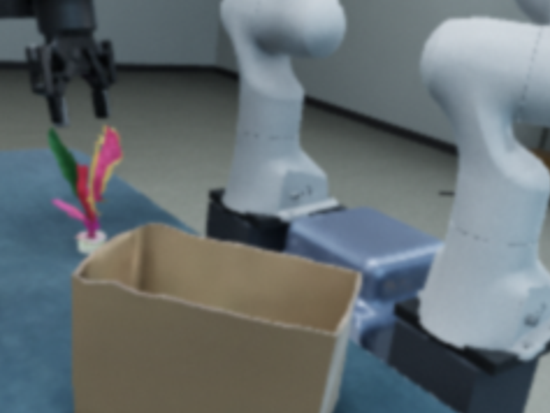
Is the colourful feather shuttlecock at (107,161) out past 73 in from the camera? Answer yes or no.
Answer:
No
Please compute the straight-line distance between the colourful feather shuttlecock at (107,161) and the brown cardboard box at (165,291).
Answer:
11.5 in
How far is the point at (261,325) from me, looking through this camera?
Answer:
21.3 in
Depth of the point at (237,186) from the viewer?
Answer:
47.3 in
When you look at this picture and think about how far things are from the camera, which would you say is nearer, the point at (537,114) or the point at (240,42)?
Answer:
The point at (537,114)
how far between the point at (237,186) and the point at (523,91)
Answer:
23.0 in
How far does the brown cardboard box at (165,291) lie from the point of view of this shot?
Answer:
27.9 in
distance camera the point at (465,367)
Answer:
31.8 in
